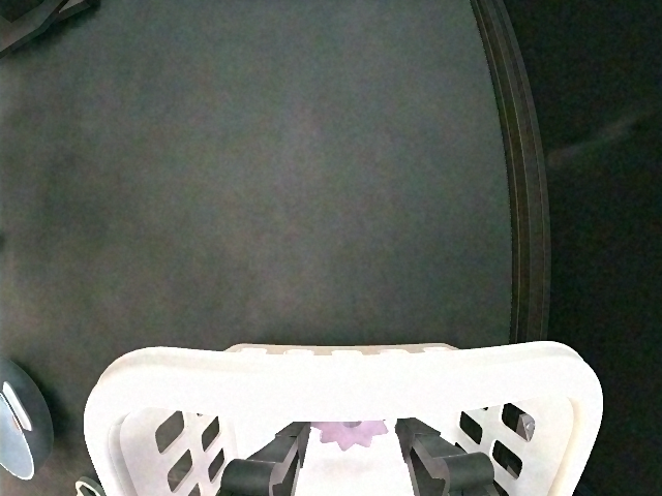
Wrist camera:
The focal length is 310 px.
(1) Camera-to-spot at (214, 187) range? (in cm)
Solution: 18.5
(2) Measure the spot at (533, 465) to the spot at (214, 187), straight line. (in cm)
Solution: 23.3
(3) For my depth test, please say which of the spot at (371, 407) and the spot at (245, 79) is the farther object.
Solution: spot at (245, 79)
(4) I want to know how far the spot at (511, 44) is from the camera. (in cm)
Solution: 17.3
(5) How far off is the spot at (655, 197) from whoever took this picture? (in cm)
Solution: 9.0
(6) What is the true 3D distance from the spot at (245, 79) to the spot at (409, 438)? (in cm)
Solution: 23.8
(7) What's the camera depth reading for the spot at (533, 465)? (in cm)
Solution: 10.0
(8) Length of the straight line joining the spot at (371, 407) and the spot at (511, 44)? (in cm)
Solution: 25.0
